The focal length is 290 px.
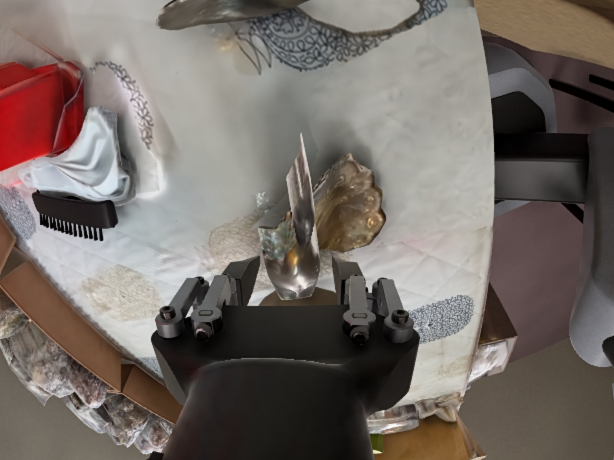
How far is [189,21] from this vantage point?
0.116 m

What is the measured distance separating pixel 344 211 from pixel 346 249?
0.119 feet

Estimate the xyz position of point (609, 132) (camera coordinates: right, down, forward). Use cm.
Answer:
(67.4, -21.8, 36.2)

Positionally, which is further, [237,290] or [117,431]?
[117,431]

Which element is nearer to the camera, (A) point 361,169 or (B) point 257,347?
(B) point 257,347

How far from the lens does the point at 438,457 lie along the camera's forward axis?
41.7cm

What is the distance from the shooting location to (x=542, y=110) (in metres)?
0.547

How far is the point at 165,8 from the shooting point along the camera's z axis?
8.2 centimetres

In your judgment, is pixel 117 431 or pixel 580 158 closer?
pixel 117 431

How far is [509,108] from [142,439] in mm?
1112

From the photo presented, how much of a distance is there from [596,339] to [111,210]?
588 millimetres

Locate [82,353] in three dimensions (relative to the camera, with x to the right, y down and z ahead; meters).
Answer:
(-0.313, 0.172, 0.292)

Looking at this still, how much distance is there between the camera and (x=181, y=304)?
97 millimetres

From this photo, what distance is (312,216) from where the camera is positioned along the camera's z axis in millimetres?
144

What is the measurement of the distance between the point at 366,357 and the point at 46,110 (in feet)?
0.794

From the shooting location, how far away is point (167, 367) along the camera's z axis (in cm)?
7.8

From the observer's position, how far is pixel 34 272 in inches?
10.28
